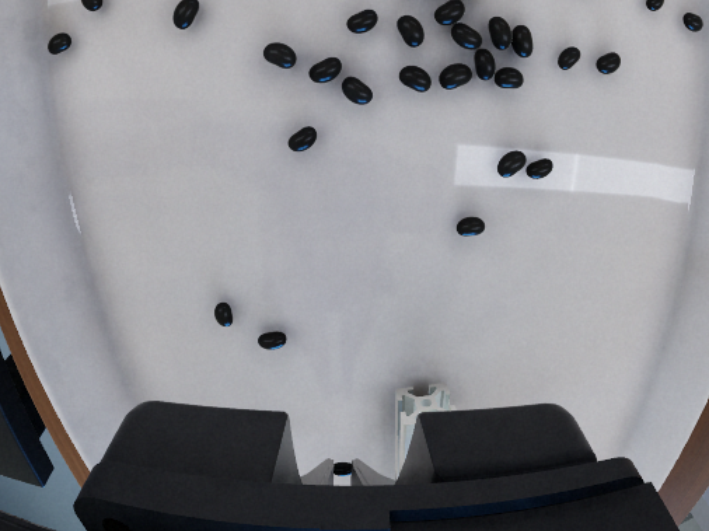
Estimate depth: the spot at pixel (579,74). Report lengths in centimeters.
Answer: 11.9 cm.
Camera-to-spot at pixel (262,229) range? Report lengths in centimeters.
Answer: 13.2 cm.
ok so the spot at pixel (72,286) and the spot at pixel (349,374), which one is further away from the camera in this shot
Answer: The spot at pixel (349,374).
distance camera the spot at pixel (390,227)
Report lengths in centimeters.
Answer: 13.5 cm.
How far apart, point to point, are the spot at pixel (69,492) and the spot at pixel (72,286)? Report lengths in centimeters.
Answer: 175.7 cm.
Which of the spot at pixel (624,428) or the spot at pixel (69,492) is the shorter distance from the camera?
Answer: The spot at pixel (624,428).
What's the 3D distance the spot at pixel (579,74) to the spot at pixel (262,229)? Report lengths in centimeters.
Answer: 11.3 cm.
